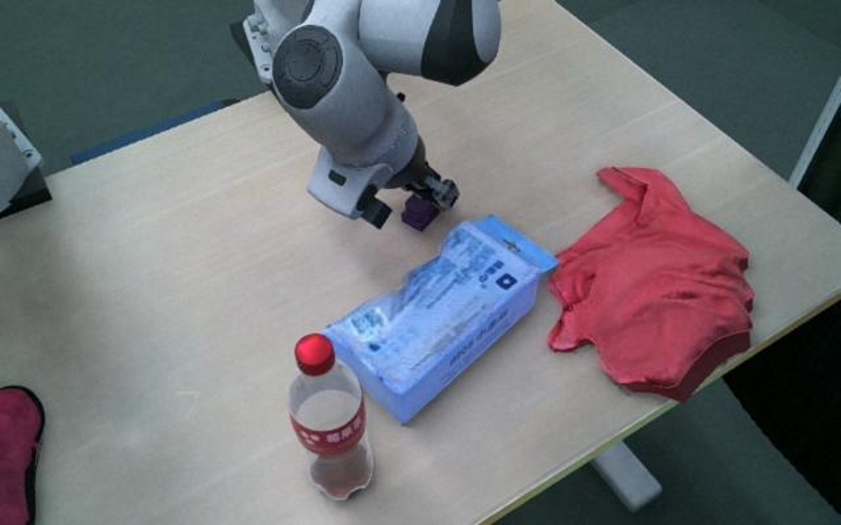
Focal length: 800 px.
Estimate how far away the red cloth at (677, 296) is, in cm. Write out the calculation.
True size ≈ 22.5 cm
Endpoints: (573, 245), (750, 332)
Size in pixels = √((750 − 573)² + (332 − 245)²) = 197 px
Depth = focal length × true size ÷ size in pixels = 800 × 22.5 ÷ 197 = 91.4 cm
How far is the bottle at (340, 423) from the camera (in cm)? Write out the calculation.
True size ≈ 6.2 cm
Endpoints: (297, 438), (366, 415)
Size in pixels = √((366 − 297)² + (438 − 415)²) = 73 px
Depth = focal length × true size ÷ size in pixels = 800 × 6.2 ÷ 73 = 67.9 cm
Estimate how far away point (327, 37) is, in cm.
68.2
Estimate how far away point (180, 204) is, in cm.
103.5
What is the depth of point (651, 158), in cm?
107.6
